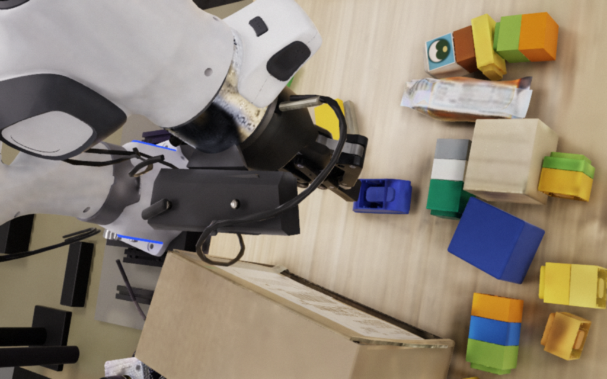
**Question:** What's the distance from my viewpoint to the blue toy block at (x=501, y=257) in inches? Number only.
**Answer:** 19.8

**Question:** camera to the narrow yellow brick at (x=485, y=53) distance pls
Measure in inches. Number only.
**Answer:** 22.3

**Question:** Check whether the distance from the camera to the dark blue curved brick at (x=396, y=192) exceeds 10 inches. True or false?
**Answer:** True.

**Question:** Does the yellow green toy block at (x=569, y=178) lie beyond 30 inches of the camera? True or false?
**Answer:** False.

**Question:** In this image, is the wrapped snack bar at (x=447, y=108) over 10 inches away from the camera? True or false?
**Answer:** True.

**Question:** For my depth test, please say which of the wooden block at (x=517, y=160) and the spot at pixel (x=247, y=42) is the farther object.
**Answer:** wooden block at (x=517, y=160)

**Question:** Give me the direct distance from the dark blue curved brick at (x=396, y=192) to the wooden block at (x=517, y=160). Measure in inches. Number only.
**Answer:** 5.3

